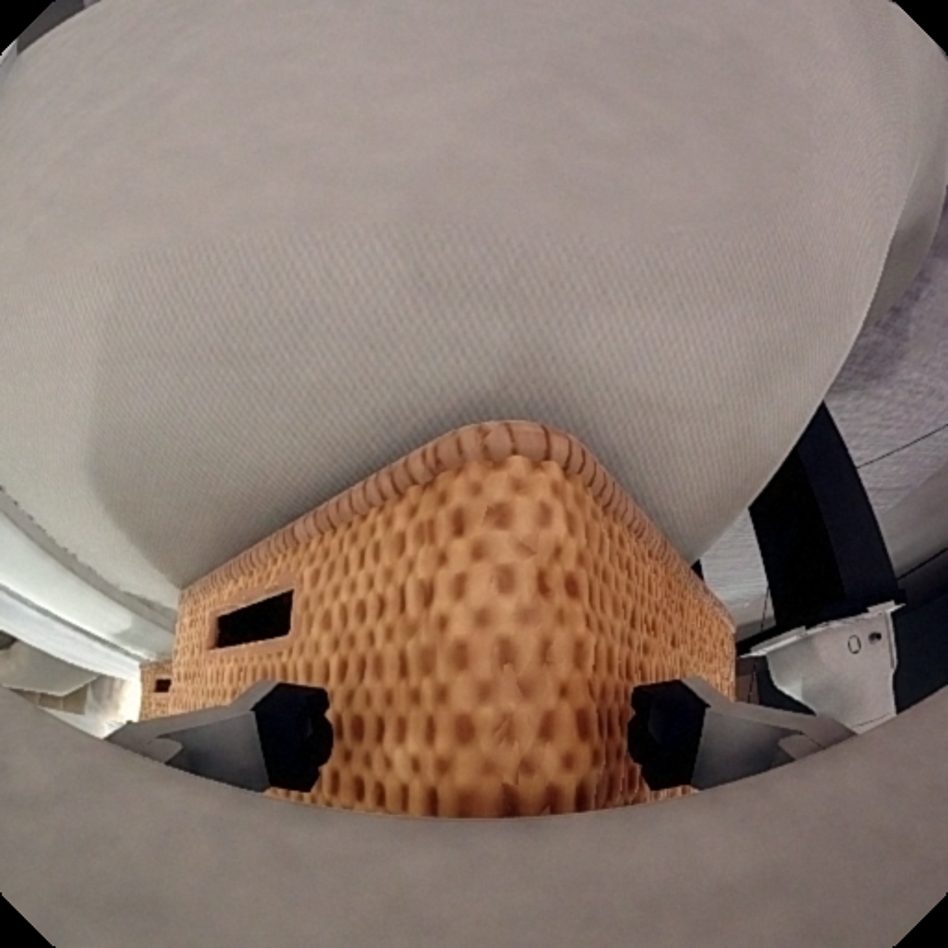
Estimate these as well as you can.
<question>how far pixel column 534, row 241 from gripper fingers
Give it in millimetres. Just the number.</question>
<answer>126</answer>
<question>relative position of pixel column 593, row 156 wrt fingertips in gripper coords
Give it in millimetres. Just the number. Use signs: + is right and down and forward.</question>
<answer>37, -155, 23</answer>
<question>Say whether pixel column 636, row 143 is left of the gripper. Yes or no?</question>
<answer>no</answer>
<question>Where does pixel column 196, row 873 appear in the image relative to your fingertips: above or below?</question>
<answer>below</answer>
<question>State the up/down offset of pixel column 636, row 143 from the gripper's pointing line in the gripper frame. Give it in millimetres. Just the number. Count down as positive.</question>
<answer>-164</answer>
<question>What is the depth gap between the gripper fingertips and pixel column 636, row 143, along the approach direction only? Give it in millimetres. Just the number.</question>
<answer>23</answer>
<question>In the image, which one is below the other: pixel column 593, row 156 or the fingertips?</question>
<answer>the fingertips</answer>
